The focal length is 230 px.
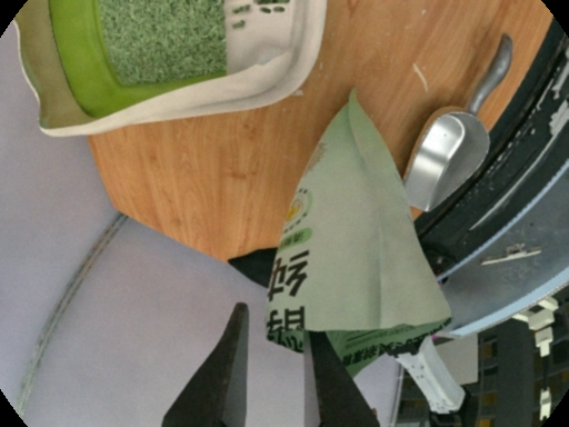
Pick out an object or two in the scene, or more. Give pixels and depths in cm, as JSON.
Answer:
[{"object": "white bag clip", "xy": [510, 249], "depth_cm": 27.7}, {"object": "grey scoop", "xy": [432, 174], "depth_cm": 24.3}]

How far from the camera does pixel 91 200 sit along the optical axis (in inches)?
19.04

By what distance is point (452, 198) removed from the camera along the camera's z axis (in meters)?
0.275

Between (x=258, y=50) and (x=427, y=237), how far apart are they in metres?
0.359

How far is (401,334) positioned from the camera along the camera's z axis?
0.132 m

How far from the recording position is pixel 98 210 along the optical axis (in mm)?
523

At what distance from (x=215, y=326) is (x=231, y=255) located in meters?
0.201

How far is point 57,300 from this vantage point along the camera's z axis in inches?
15.41

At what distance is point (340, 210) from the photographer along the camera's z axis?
126mm

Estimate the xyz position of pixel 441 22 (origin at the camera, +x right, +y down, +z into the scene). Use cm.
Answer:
(15.1, -18.3, 12.9)

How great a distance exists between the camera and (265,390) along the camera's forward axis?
45.9 centimetres

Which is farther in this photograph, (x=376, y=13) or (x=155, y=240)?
(x=155, y=240)

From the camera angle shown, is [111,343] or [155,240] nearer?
[111,343]

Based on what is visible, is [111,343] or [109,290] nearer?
[111,343]

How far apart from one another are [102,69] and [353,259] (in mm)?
421

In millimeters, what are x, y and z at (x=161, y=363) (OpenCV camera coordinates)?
(-308, 375, 435)

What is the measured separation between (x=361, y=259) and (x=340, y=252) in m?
0.011

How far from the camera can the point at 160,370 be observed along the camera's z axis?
0.421m
